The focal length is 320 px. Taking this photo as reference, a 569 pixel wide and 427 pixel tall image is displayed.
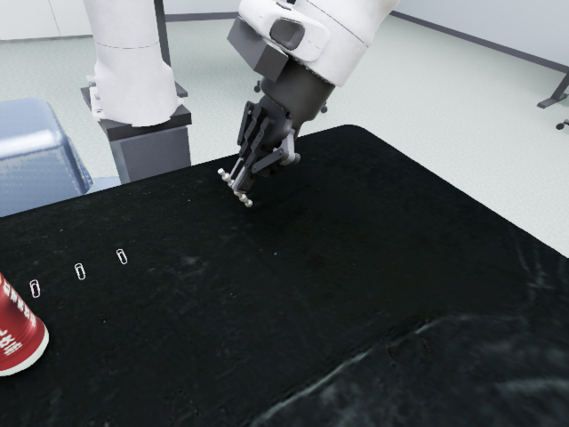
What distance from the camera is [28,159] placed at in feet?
1.97

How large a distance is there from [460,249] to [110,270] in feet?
1.69

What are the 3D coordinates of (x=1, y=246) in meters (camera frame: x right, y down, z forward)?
(-0.372, 0.044, 0.422)

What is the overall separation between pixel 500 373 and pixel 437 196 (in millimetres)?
328

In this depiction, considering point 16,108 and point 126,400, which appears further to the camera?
point 16,108

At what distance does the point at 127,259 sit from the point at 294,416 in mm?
284

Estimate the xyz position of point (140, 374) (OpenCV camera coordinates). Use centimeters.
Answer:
(-14.8, 16.5, 32.8)

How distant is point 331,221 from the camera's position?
529mm

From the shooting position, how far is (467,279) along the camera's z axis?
470 mm

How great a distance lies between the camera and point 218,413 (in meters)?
0.31

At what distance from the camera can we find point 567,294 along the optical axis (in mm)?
470

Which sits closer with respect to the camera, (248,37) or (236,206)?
(248,37)

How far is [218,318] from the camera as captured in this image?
38.2 cm

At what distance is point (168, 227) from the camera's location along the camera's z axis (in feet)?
1.57

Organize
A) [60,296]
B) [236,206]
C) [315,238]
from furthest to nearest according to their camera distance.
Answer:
1. [236,206]
2. [315,238]
3. [60,296]

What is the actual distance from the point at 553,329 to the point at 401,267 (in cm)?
20.3

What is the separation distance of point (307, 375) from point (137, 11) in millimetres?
605

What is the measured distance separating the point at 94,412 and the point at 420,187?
60.0cm

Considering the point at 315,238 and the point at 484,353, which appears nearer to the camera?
the point at 484,353

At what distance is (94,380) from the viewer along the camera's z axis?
32.0 cm

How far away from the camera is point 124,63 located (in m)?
0.57

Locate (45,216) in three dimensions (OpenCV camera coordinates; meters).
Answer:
(-0.348, 0.005, 0.468)

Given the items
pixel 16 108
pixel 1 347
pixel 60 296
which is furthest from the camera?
pixel 16 108
